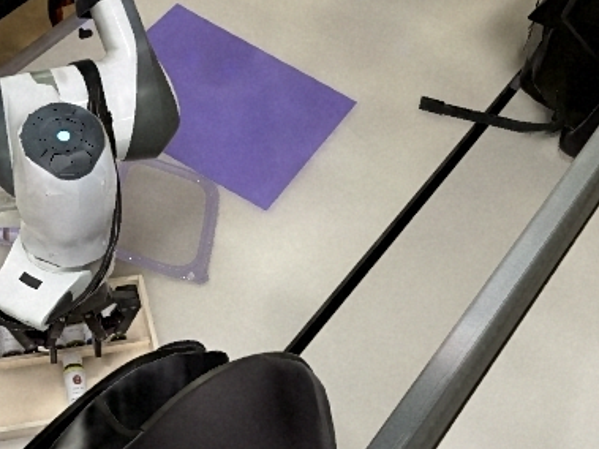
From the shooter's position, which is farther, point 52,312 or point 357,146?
point 357,146

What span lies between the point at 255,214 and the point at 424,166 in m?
0.27

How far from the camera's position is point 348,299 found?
1345mm

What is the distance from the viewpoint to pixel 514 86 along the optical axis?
5.461ft

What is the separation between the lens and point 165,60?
155.8 cm

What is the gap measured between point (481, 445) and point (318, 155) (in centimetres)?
47.7

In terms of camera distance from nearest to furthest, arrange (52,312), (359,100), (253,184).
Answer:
1. (52,312)
2. (253,184)
3. (359,100)

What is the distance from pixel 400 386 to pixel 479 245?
0.26 metres

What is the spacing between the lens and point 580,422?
1.28 meters

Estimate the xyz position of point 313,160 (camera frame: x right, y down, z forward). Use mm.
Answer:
(20, -90, 1483)

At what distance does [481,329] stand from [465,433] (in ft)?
1.42

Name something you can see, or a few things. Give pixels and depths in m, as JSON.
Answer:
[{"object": "purple sheet", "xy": [245, 108], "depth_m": 1.523}]

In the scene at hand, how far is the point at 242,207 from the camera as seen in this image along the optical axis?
1413mm

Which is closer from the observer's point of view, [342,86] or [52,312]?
[52,312]

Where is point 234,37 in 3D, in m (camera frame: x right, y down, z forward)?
(-0.098, -0.284, 1.610)

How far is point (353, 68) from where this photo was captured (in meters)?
1.61

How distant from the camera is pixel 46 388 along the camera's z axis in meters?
1.21

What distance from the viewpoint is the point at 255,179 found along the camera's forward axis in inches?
56.84
